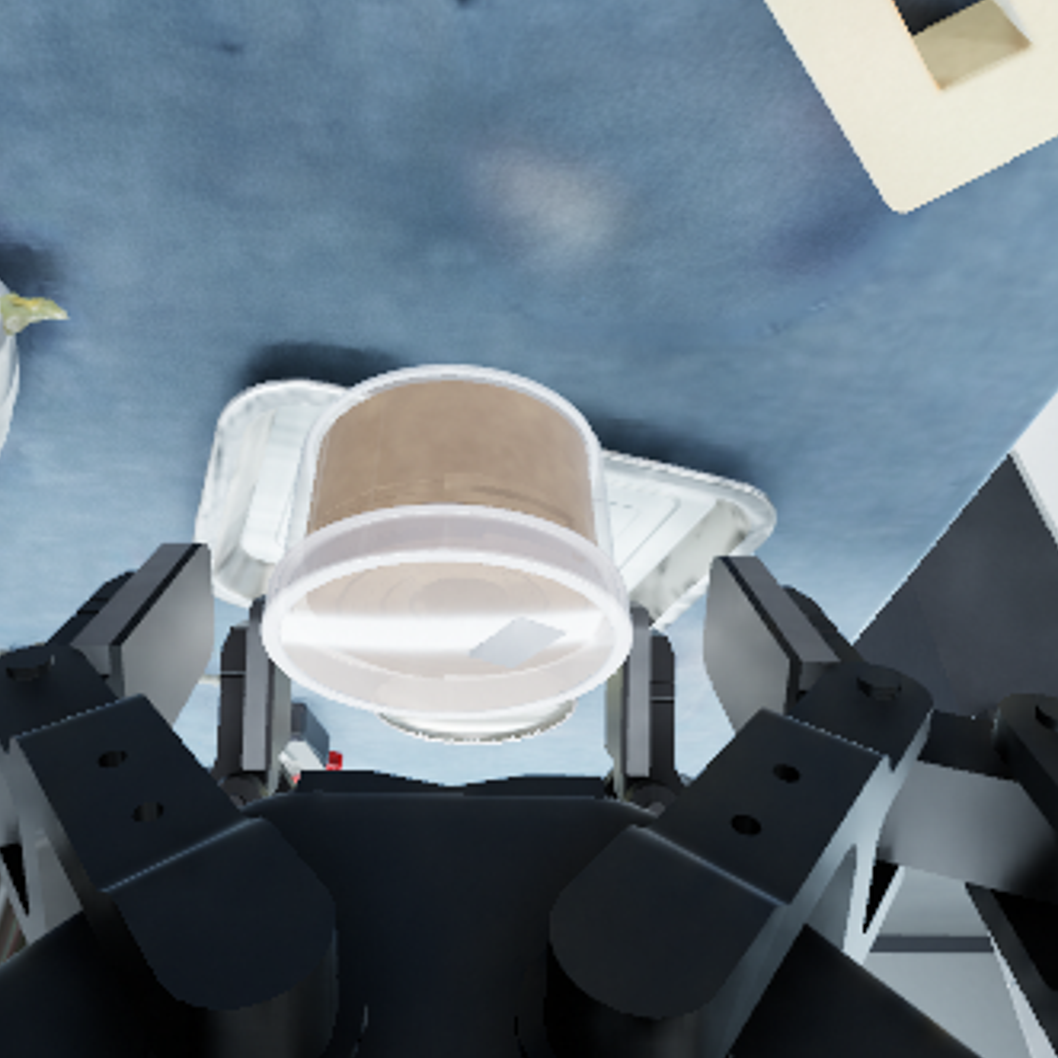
Question: How much jaw opening does the round container near (465, 567) require? No need to be exact. Don't use digits.
Answer: seven centimetres

Question: which one is more distant the pale yellow block near (938, 107) or the round container near (465, 567)
Answer: the pale yellow block

Question: Please give distance of the round container near (465, 567) from the pale yellow block near (938, 107). No need to be exact. Don't use digits.
Answer: eighteen centimetres

